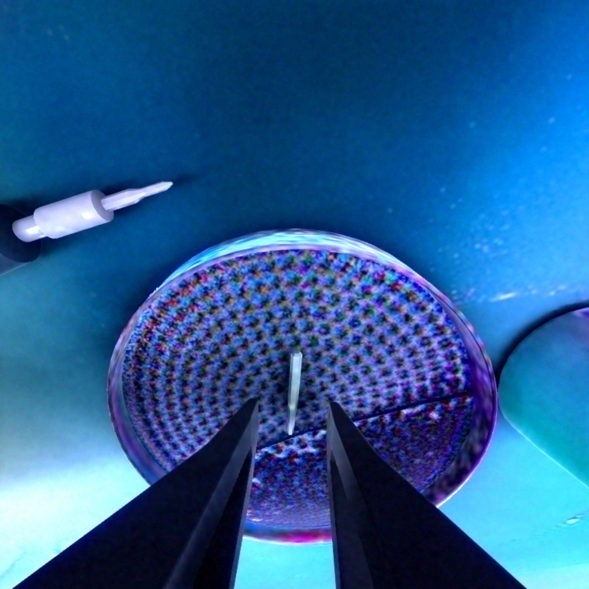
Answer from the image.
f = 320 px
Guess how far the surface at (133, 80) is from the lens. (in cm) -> 9.1
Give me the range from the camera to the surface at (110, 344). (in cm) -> 12.5
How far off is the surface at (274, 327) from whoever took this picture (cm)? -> 10.6
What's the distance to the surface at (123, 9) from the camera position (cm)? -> 8.5
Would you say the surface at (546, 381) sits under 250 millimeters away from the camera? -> Yes
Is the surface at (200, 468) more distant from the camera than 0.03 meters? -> Yes
